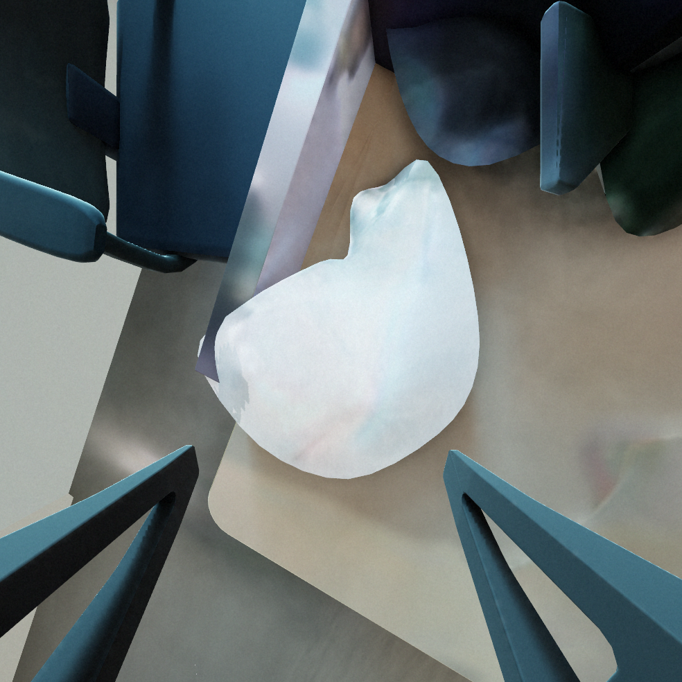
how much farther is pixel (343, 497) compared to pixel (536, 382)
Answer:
5.2 cm
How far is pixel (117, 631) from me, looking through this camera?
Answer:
6.6 cm
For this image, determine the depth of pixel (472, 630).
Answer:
25.3 cm
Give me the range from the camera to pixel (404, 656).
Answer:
110.4 cm
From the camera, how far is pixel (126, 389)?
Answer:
128.3 cm
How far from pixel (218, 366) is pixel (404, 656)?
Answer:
162.0 cm
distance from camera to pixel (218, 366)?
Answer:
21.0 cm
